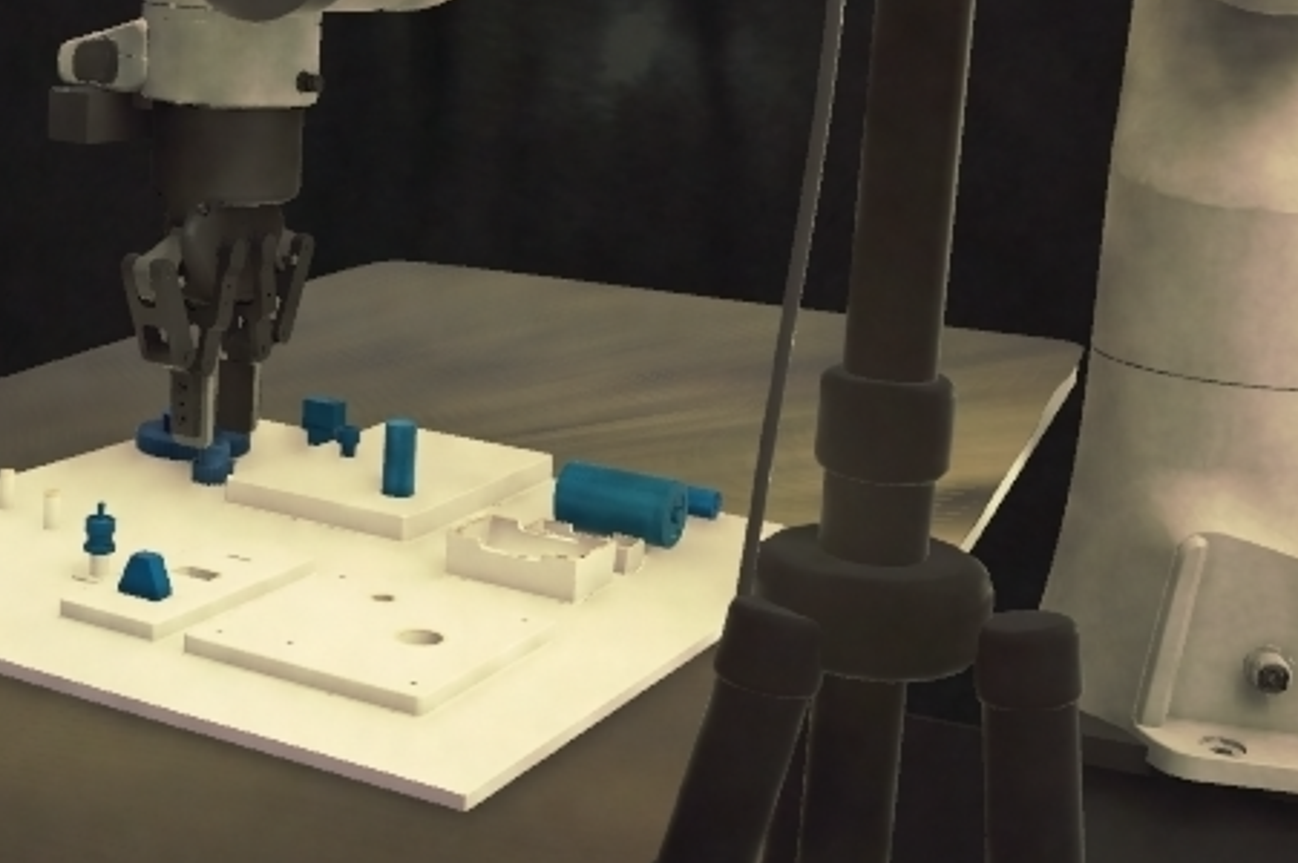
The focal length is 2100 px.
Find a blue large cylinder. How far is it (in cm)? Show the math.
Location: (625, 507)
Edge pixels: (555, 491), (687, 517)
Apparent size = √((687 - 555)² + (517 - 491)²) = 135 px
Real size ≈ 6.5 cm
Depth = focal length · real size / apparent size = 2100 · 6.5 / 135 = 101.1 cm
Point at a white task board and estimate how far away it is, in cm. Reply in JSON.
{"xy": [343, 622], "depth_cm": 85.2}
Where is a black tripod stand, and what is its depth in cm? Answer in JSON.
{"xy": [827, 683], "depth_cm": 51.7}
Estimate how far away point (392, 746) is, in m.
0.751
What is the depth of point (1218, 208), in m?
0.779
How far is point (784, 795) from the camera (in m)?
0.571
